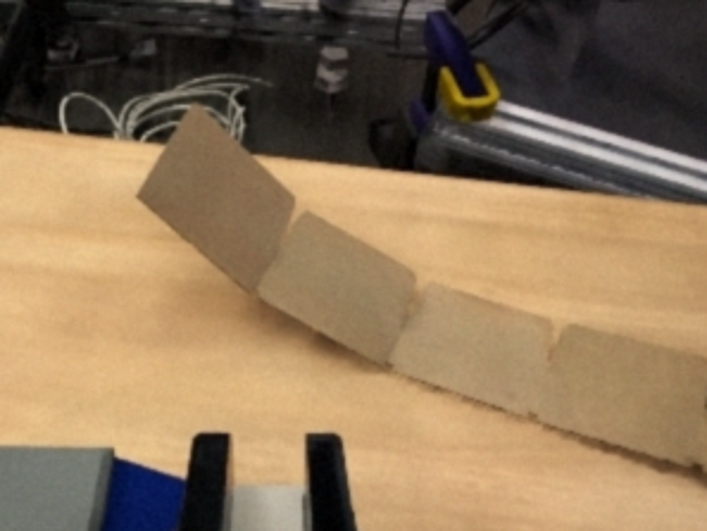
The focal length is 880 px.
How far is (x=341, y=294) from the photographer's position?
299mm

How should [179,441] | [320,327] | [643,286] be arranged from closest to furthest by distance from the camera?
1. [179,441]
2. [320,327]
3. [643,286]

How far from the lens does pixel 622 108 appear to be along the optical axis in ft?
1.849

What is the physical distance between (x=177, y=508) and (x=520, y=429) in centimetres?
14.3

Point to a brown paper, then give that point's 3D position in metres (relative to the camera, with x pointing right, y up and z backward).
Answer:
(329, 275), at (-0.008, -0.003, -0.301)

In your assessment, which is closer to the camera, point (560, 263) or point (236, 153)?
point (236, 153)

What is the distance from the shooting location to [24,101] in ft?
6.321

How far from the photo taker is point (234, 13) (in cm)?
179.6

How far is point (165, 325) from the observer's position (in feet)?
0.974

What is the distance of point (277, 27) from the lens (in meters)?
1.806

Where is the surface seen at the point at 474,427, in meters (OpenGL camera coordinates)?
(0.039, -0.052, -0.282)

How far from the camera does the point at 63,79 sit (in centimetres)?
198.6

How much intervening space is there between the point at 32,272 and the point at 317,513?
206 mm

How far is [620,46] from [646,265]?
31.5cm

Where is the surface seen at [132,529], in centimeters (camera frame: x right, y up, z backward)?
(-4.3, -5.1, -16.4)

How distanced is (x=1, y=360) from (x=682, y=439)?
0.723 ft

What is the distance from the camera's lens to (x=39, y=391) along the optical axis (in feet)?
0.899

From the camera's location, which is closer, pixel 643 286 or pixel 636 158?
pixel 643 286
